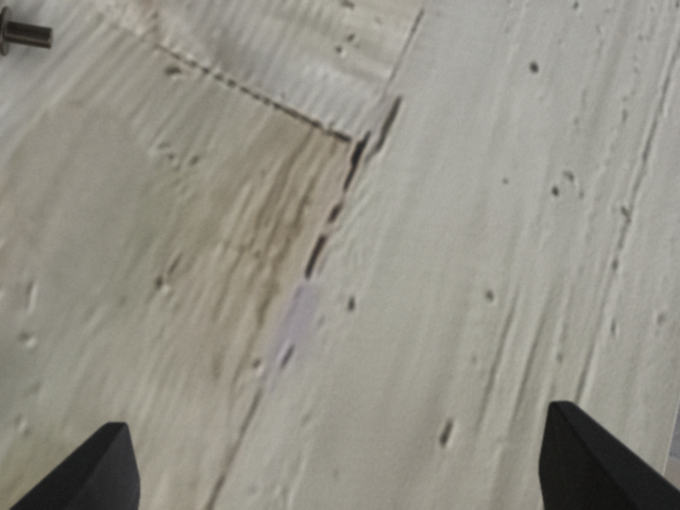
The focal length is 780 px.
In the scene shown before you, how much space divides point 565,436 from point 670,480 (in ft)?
3.07

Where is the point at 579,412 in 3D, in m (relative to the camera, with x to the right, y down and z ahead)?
(0.031, 0.021, 0.102)

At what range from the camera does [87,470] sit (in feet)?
0.31

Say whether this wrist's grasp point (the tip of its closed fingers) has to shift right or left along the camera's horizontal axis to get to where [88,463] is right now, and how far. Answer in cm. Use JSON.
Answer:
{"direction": "left", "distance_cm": 3.1}

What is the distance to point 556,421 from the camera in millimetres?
105

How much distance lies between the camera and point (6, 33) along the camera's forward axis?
0.22 metres

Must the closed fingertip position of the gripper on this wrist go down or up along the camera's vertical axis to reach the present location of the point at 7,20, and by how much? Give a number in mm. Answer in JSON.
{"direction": "up", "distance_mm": 93}

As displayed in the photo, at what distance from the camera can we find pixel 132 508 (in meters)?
0.11

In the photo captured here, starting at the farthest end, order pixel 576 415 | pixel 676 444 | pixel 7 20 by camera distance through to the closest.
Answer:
pixel 676 444 → pixel 7 20 → pixel 576 415

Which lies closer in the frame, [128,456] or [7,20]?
[128,456]

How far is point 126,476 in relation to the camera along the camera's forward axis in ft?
0.36

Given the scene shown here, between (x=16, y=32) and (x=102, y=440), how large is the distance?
6.13 inches

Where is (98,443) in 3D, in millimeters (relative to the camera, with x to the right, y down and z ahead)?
(-32, 25, 101)

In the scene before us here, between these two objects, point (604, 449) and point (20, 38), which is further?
point (20, 38)

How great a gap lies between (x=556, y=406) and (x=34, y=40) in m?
0.18

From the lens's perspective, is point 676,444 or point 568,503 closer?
point 568,503

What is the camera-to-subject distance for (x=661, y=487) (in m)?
0.08

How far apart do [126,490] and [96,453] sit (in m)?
0.01

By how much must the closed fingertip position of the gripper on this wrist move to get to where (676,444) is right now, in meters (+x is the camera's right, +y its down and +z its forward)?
(0.363, 0.178, 0.738)

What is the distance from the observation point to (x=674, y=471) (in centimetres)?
88.5

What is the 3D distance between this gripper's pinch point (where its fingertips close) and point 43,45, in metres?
0.16

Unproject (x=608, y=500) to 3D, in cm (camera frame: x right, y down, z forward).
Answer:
(2.9, 2.7, 8.6)

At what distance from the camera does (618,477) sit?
0.09 m

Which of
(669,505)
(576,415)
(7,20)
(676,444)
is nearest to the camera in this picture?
(669,505)

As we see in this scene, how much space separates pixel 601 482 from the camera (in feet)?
0.29
